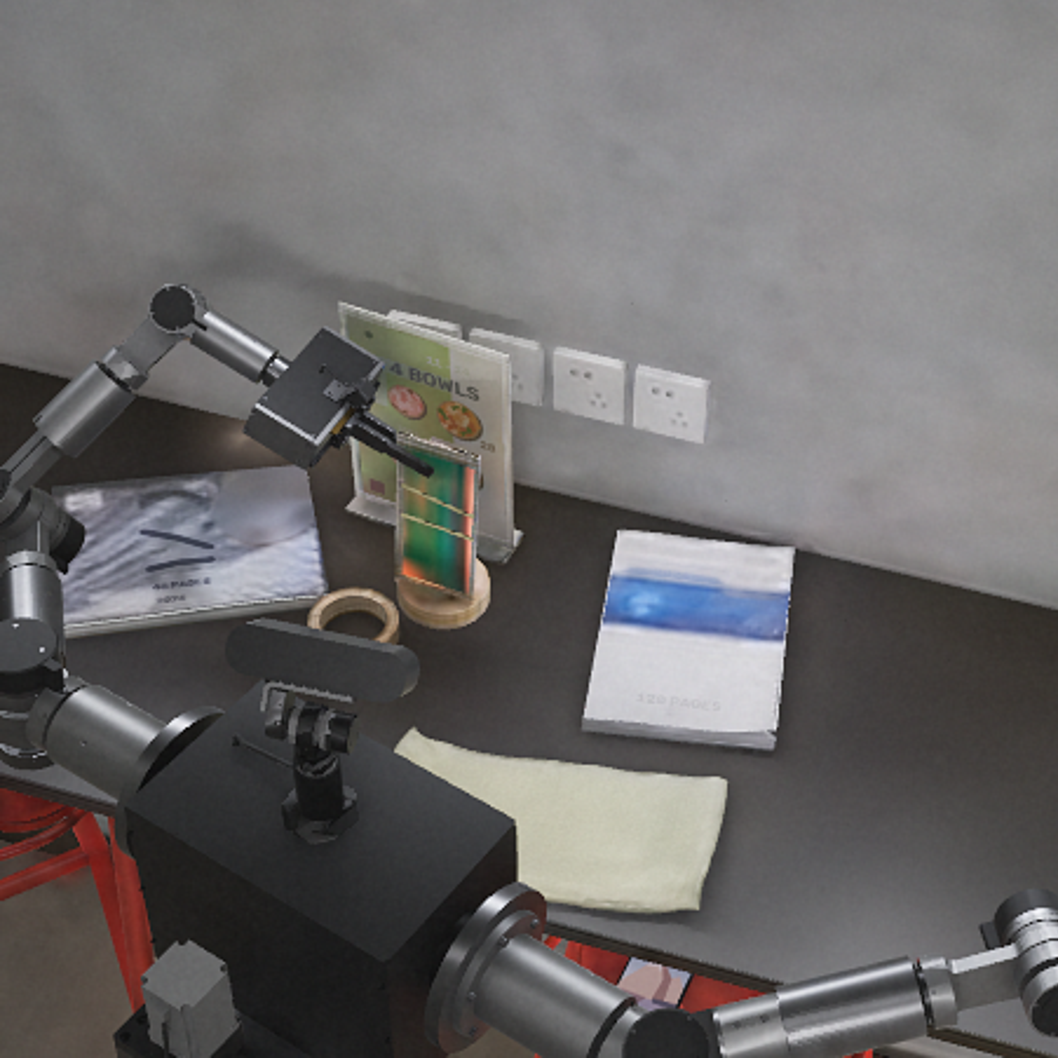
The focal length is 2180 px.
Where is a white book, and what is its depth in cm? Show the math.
Location: (707, 632)
Edge pixels: (598, 629), (783, 649)
Apparent span = sqrt((783 - 598)^2 + (649 - 629)^2) = 186 px
Actual span: about 21.4 cm
Depth = focal length * actual span / apparent span = 2180 * 21.4 / 186 = 250.8 cm
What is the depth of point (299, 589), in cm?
253.2
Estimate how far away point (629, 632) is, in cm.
250.4
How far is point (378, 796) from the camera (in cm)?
190.1
